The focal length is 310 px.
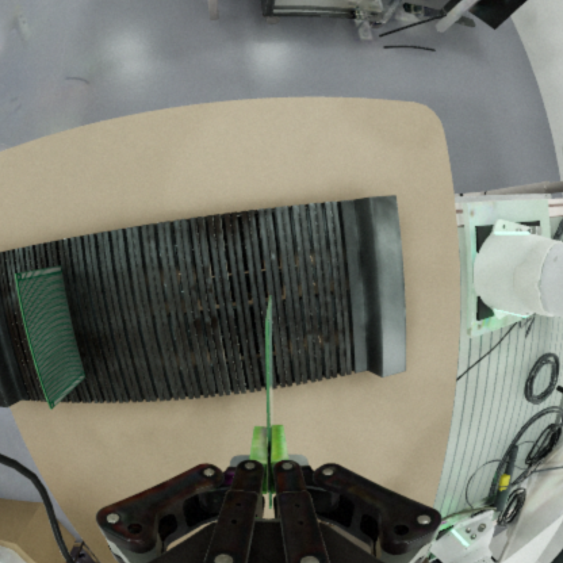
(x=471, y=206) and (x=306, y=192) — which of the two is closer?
(x=306, y=192)

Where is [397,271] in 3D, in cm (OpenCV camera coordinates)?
(10.8, -0.9, 27.9)

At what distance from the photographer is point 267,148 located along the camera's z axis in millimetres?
296

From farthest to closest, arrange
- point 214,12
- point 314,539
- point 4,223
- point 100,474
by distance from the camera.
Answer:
point 214,12, point 100,474, point 4,223, point 314,539

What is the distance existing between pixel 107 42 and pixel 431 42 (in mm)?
1677

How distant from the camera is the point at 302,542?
0.076 metres

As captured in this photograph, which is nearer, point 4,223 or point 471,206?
point 4,223

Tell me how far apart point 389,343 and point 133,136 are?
1.093ft

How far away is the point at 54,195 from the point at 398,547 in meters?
0.392

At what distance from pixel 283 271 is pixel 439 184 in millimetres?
216

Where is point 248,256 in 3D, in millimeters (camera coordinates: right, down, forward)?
(-30, -23, 283)

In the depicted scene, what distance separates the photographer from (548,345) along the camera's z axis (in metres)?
0.570

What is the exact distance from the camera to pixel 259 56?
44.28 inches

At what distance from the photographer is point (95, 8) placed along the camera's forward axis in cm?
95.2

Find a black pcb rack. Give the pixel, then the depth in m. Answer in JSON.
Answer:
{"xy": [122, 302], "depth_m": 0.273}

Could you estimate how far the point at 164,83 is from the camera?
1088mm

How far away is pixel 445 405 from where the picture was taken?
1.222 feet

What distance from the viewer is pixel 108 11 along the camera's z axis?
970 mm
